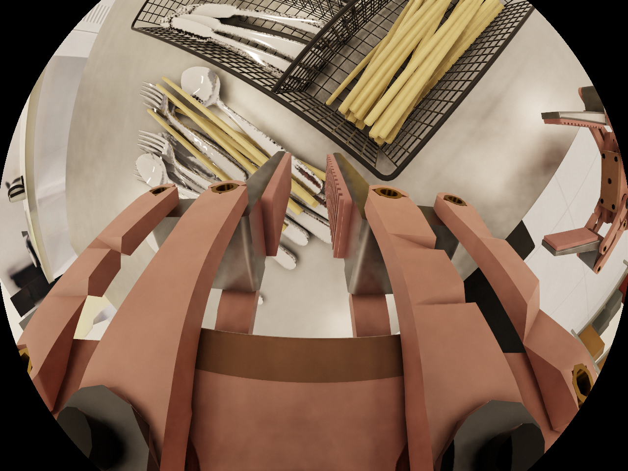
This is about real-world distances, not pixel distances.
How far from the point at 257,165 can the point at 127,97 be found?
0.811 ft

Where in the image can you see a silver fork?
(168, 158)

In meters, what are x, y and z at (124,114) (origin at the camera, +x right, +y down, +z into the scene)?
(-0.268, -0.172, 0.192)

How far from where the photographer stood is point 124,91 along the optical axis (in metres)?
0.179

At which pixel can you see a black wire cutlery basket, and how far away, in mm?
(369, 167), 122 mm

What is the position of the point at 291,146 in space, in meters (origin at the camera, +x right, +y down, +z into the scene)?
(-0.020, -0.077, 0.177)

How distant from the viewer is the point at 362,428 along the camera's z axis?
1.3 centimetres

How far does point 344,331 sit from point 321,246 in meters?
0.116

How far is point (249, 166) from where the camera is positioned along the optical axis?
17.6cm

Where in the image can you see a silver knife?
(259, 39)

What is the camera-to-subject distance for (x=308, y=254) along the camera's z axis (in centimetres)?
21.4

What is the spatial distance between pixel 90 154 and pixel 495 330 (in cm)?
85.2

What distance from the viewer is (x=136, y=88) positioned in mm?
176

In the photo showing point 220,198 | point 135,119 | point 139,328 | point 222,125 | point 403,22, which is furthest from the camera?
point 135,119

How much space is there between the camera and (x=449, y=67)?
114mm

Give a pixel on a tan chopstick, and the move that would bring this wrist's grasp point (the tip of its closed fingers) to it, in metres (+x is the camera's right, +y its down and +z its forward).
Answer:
(223,176), offset (-0.080, -0.023, 0.080)

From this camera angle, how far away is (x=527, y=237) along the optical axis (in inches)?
21.93

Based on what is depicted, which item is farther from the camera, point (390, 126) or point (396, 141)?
point (396, 141)

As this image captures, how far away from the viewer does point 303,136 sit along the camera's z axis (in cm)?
17.2

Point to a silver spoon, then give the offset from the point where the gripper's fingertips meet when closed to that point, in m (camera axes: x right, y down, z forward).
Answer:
[202, 90], offset (-0.109, -0.114, 0.061)

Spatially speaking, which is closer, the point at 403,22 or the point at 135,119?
the point at 403,22

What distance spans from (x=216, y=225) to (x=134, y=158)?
31.3 cm
